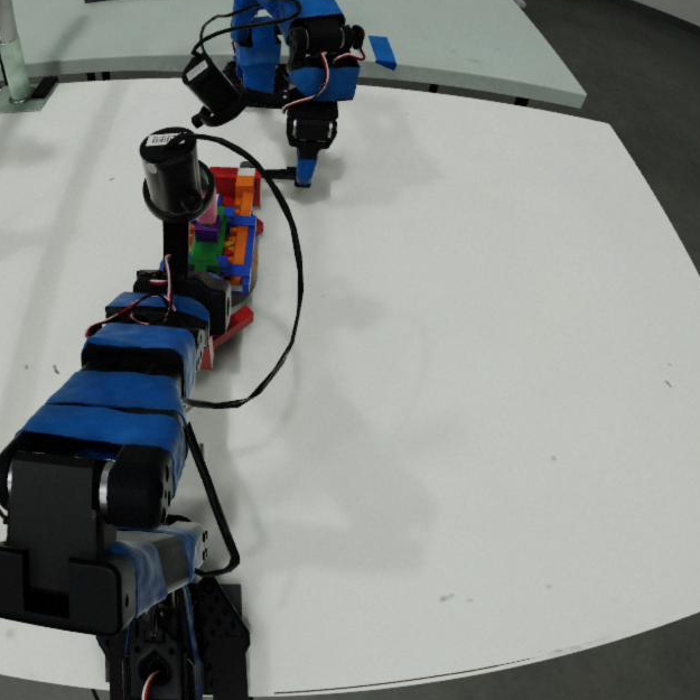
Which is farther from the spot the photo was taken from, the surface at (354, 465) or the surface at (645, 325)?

The surface at (645, 325).

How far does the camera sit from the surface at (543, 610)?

About 0.386m.

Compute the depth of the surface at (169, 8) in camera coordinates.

About 0.836m.

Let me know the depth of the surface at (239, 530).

About 0.392m.

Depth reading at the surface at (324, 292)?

About 0.524m.

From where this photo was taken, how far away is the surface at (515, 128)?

About 0.745m.

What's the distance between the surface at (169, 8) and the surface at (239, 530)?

About 0.934m.

